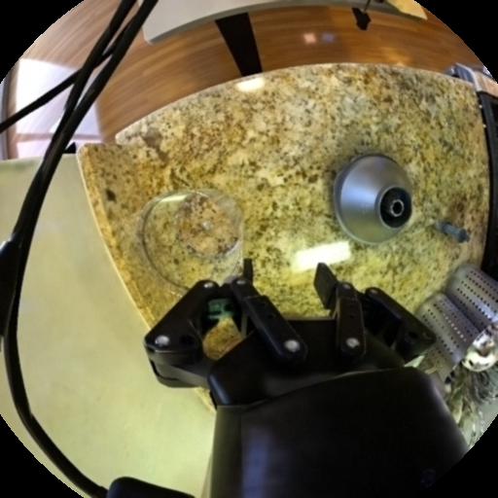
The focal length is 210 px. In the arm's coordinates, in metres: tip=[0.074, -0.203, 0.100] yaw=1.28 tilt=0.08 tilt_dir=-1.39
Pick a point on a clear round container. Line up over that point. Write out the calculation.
Clear round container: pixel (210, 245)
Going straight down, the gripper lands at: (277, 222)
Error right in the image ≈ -0.104 m
Error up in the image ≈ -0.048 m
Image right, in the arm's axes = (cos(yaw), sin(yaw)) = (cos(1.28), sin(1.28)) = (0.287, 0.958)
Image up, in the arm's axes = (-sin(yaw), cos(yaw)) = (-0.958, 0.287)
Move = error right × image right + error up × image up = -0.104 × (0.287, 0.958) + (-0.048) × (-0.958, 0.287) = (0.016, -0.113) m
Target = tip + move = (0.074, -0.203) + (0.016, -0.113) = (0.090, -0.316) m
Length of the move = √(0.016² + (-0.113)²) = 0.114 m
Lined up before moving (within 0.02 m)? 0.114 ≥ 0.02, so no
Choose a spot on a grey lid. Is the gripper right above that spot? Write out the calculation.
Grey lid: pixel (375, 210)
Going straight down, the gripper lands at: (277, 222)
Error right in the image ≈ 0.115 m
Error up in the image ≈ 0.050 m
Image right, in the arm's axes = (cos(yaw), sin(yaw)) = (cos(1.28), sin(1.28)) = (0.287, 0.958)
Image up, in the arm's axes = (-sin(yaw), cos(yaw)) = (-0.958, 0.287)
Move = error right × image right + error up × image up = 0.115 × (0.287, 0.958) + 0.050 × (-0.958, 0.287) = (-0.015, 0.125) m
Target = tip + move = (0.074, -0.203) + (-0.015, 0.125) = (0.059, -0.078) m
Length of the move = √((-0.015)² + 0.125²) = 0.126 m
Lined up (within 0.02 m)? 0.126 ≥ 0.02, so no
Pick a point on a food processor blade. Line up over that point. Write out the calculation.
Food processor blade: pixel (445, 230)
Going straight down, the gripper lands at: (277, 222)
Error right in the image ≈ 0.332 m
Error up in the image ≈ 0.037 m, ignoring height (the point only appears below the landing spot because of the viewpoint)
Image right, in the arm's axes = (cos(yaw), sin(yaw)) = (cos(1.28), sin(1.28)) = (0.287, 0.958)
Image up, in the arm's axes = (-sin(yaw), cos(yaw)) = (-0.958, 0.287)
Move = error right × image right + error up × image up = 0.332 × (0.287, 0.958) + 0.037 × (-0.958, 0.287) = (0.060, 0.329) m
Target = tip + move = (0.074, -0.203) + (0.060, 0.329) = (0.134, 0.126) m
Length of the move = √(0.060² + 0.329²) = 0.334 m
Lined up before moving (within 0.02 m)? 0.334 ≥ 0.02, so no
